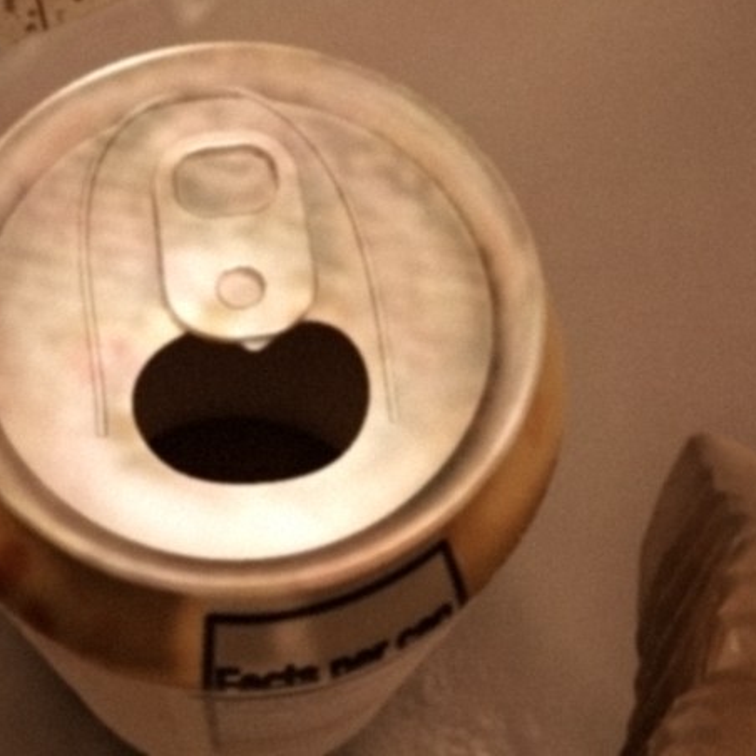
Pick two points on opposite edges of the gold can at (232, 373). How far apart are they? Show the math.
Real size ≈ 6.2 cm
Opposite edges: (13, 623), (454, 122)
Apparent size = √((454 − 13)² + (623 − 122)²) = 667 px
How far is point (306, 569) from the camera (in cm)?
8.9
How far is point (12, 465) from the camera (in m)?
0.097
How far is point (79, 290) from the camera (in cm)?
10.4
